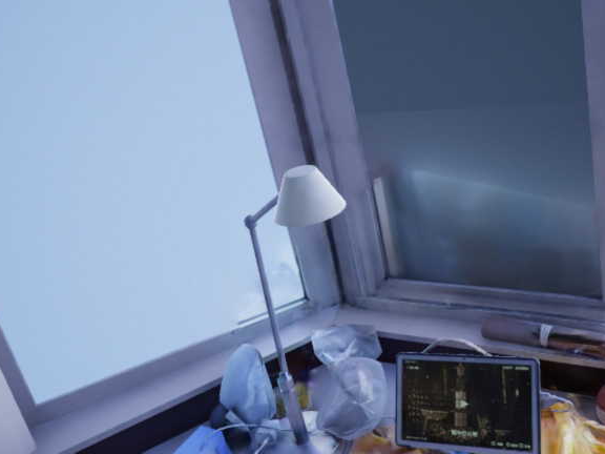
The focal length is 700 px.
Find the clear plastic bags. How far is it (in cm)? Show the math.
Pixel: (350, 419)
Opposite edges: (341, 438), (370, 358)
Span in pixels = sqrt((370 - 341)**2 + (438 - 358)**2) = 85 px
Real span ~ 17.5 cm
Depth = focal length * real span / span in pixels = 700 * 17.5 / 85 = 144.1 cm
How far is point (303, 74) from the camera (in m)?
1.49
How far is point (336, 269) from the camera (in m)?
1.70
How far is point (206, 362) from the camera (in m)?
1.63
